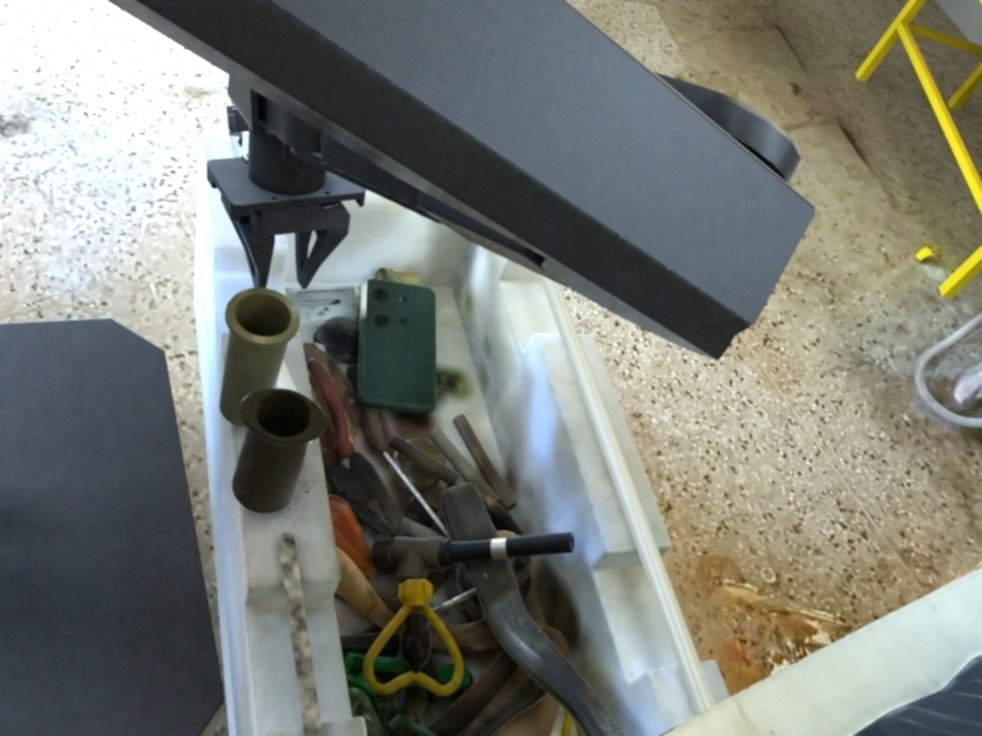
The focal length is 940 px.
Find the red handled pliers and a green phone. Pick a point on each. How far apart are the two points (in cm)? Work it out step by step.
Red handled pliers: pixel (348, 481), depth ≈ 90.1 cm
Green phone: pixel (397, 362), depth ≈ 98.6 cm
Gap in the image plane ≈ 12.1 cm
Depth gap = 98.6 - 90.1 = 8.5 cm
Total distance = sqrt(gap in the image plane^2 + depth gap^2) = sqrt(12.1^2 + 8.5^2) = 14.8 cm
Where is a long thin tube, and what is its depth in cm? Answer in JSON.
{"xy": [699, 691], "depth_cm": 72.5}
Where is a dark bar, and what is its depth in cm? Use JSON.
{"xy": [524, 701], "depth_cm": 79.1}
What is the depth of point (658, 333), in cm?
49.1
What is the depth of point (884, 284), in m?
2.339
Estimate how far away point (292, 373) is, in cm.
80.0
